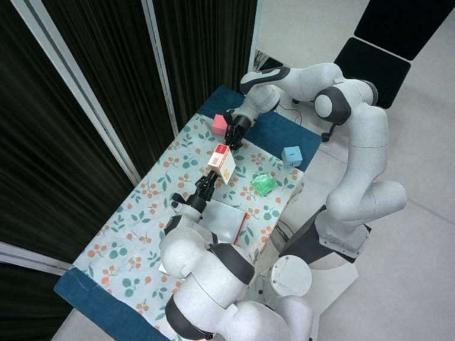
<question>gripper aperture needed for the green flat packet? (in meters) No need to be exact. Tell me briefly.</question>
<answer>I'd put it at 0.1 m.</answer>
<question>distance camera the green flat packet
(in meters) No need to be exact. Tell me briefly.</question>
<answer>1.4 m.</answer>
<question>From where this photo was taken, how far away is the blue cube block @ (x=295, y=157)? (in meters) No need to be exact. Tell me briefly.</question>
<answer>It's roughly 1.4 m from the lens.</answer>
